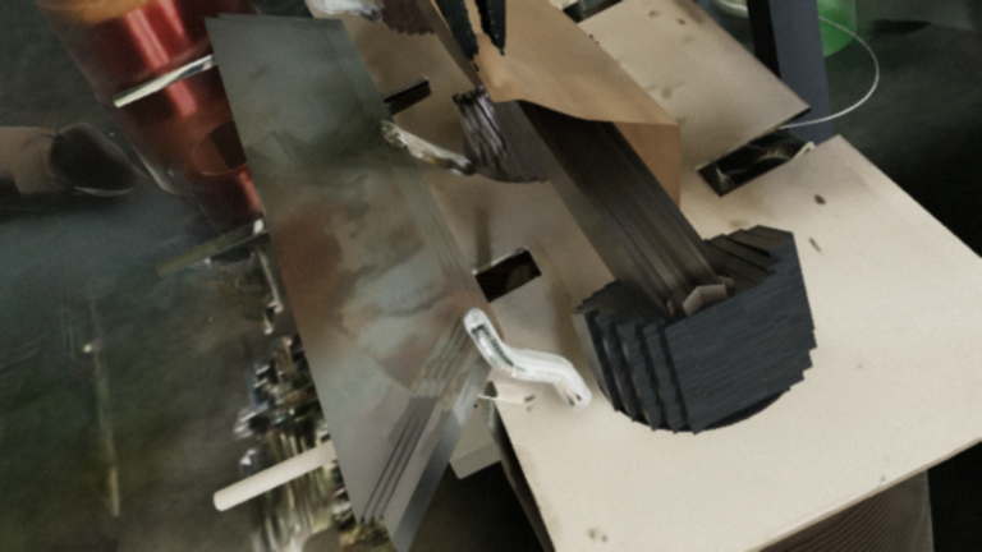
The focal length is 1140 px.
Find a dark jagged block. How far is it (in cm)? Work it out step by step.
Pixel: (698, 354)
Opposite edges: (599, 386), (806, 292)
Apparent size = √((806 - 599)² + (386 - 292)²) = 227 px
Actual size ≈ 9.2 cm
Depth = focal length × actual size / apparent size = 1140 × 9.2 / 227 = 46.2 cm
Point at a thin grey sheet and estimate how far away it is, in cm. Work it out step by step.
Pixel: (315, 134)
Opposite edges: (280, 271), (426, 227)
Apparent size = √((426 - 280)² + (271 - 227)²) = 152 px
Actual size ≈ 7.6 cm
Depth = focal length × actual size / apparent size = 1140 × 7.6 / 152 = 57.0 cm
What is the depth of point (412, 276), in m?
0.523
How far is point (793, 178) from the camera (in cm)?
55.4
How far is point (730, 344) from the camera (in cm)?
43.8
